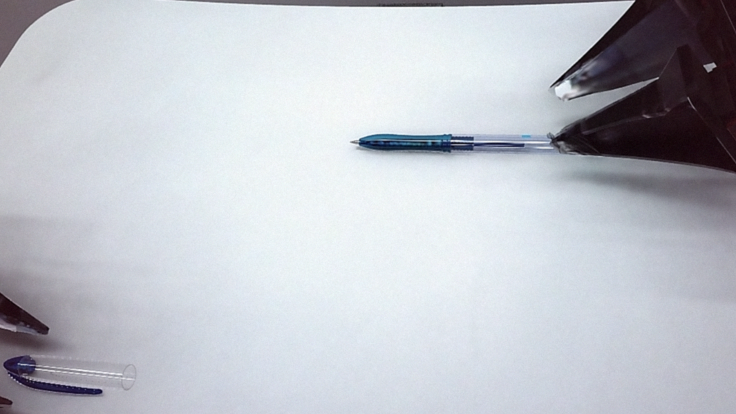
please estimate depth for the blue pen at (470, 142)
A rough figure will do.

34cm.

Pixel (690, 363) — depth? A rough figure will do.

27cm.

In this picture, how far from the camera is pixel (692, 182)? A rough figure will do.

32cm.

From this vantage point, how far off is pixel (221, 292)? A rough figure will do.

33cm.

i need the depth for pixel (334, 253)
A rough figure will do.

33cm.

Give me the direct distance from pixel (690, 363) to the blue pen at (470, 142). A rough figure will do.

15cm.

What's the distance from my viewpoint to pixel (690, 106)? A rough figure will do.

27cm.

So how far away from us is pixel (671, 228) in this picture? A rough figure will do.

31cm.

